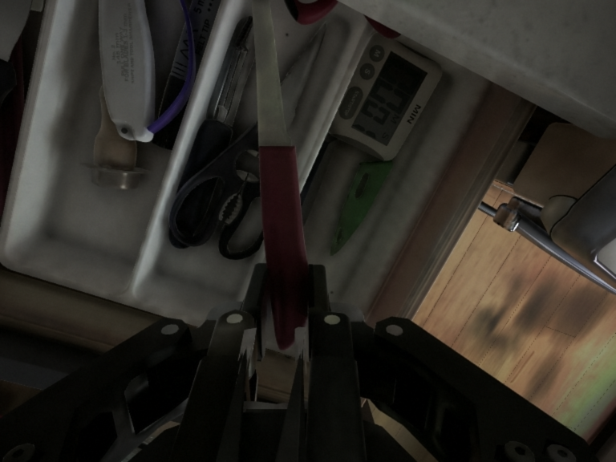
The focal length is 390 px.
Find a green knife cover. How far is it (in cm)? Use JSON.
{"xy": [351, 208], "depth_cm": 34.2}
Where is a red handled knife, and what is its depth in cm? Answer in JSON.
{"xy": [282, 182], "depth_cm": 14.3}
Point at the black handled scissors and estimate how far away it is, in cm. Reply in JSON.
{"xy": [249, 139], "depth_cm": 29.9}
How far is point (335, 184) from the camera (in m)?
0.339
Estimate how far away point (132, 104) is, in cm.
25.9
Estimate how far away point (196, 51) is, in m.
0.278
